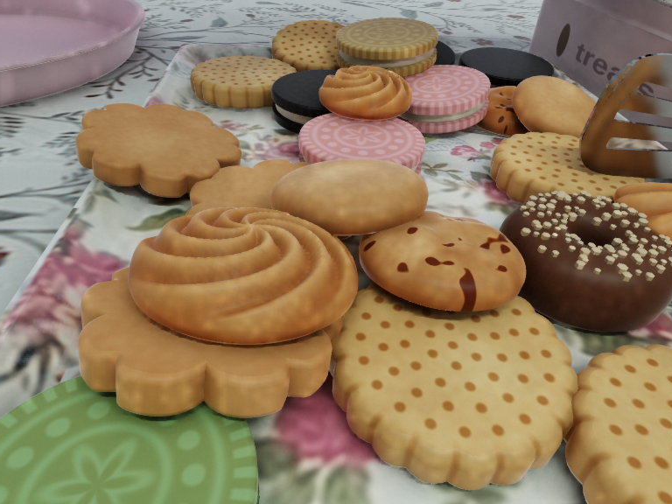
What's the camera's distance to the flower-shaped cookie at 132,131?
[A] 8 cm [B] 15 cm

[B] 15 cm

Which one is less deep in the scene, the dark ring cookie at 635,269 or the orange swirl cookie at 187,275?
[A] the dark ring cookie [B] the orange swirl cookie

[B] the orange swirl cookie

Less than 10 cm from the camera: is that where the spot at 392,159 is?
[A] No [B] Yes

[A] No

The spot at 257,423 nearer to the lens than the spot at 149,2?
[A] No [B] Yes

[B] Yes

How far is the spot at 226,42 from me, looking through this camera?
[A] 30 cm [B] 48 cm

[A] 30 cm

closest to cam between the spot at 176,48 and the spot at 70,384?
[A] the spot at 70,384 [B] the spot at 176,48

[A] the spot at 70,384

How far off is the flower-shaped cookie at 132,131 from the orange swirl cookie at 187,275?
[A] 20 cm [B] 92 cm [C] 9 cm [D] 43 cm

[C] 9 cm

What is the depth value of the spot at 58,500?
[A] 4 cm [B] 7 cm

[B] 7 cm

